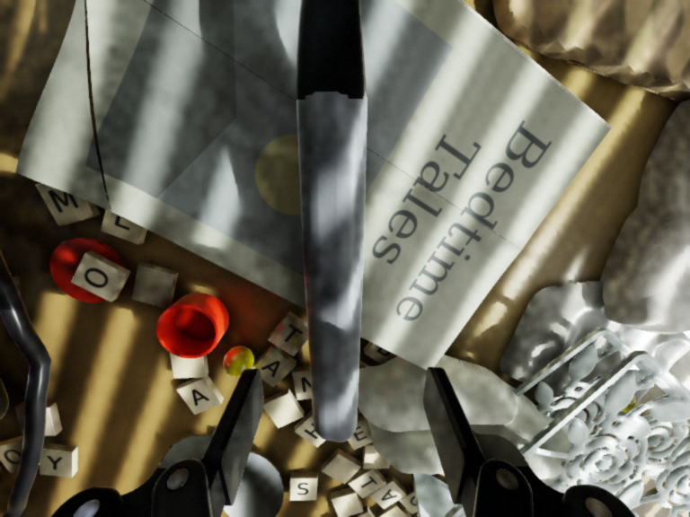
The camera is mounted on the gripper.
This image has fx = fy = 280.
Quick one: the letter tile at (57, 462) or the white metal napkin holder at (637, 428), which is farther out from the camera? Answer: the letter tile
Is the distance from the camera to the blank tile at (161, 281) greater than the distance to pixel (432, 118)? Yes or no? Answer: yes
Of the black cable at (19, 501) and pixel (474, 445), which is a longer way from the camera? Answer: the black cable at (19, 501)
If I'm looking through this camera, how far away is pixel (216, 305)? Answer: 14.6 cm
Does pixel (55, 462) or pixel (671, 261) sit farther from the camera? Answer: pixel (55, 462)
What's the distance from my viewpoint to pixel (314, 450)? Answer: 18.3 cm
